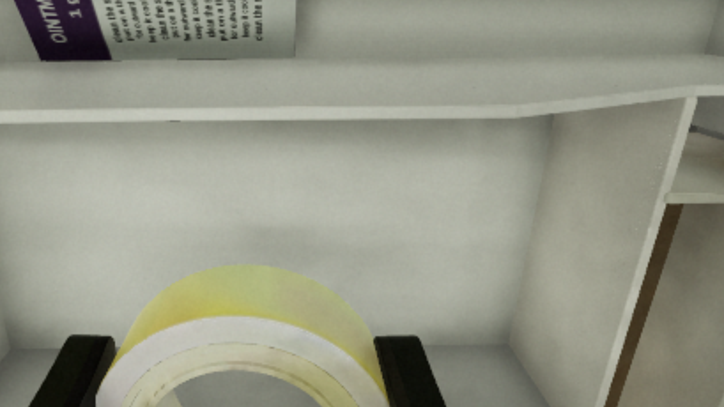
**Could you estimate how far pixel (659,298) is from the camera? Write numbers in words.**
One hundred forty-five millimetres.

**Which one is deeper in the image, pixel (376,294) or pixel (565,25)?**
Pixel (376,294).

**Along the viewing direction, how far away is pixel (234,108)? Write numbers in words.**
Sixty-eight millimetres.

